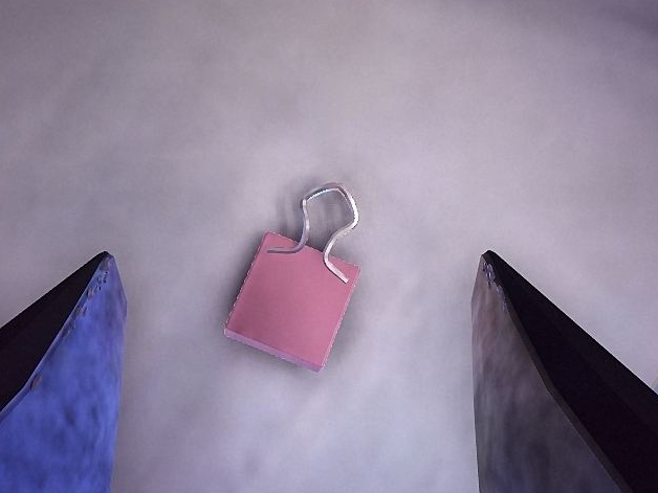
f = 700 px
<question>Looking at this photo, would you say the spot at (83, 406) is nearer to the camera than the spot at (359, 102)?</question>
<answer>Yes.</answer>
<question>Is the spot at (457, 20) less than 170 millimetres away from where the picture was taken?</question>
<answer>Yes.</answer>
<question>Distance of the spot at (39, 238) from camera < 200 millimetres?</question>
<answer>Yes.</answer>
<question>The spot at (441, 198) is how far from the camera? Say it as you would aloud.</question>
<answer>One hundred nineteen millimetres.</answer>
<question>What distance separates the spot at (634, 277) from the camera? Say it as you would aloud.</question>
<answer>One hundred eighteen millimetres.</answer>
<question>Need depth of the spot at (351, 153) from the camera. Say it as you would aloud.</question>
<answer>One hundred nineteen millimetres.</answer>
